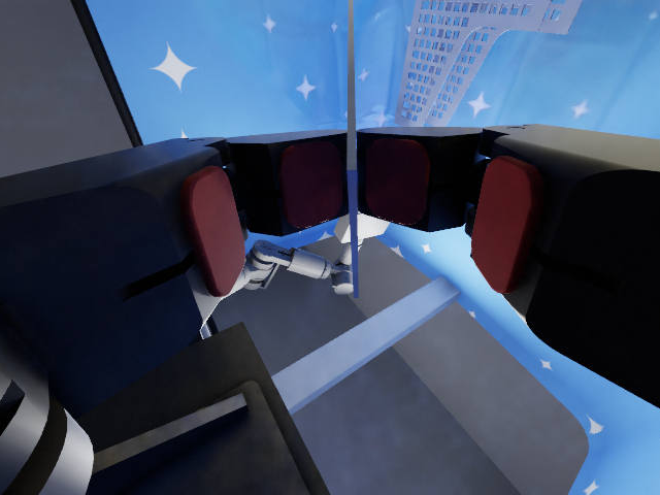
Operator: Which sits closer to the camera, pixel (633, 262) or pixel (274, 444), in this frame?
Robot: Pixel (633, 262)
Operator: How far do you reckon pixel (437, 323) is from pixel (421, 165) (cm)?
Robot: Roughly 172.7 centimeters
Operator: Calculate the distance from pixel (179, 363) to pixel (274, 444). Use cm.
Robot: Roughly 13.8 centimeters
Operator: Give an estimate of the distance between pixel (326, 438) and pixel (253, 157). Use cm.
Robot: Roughly 201.2 centimeters
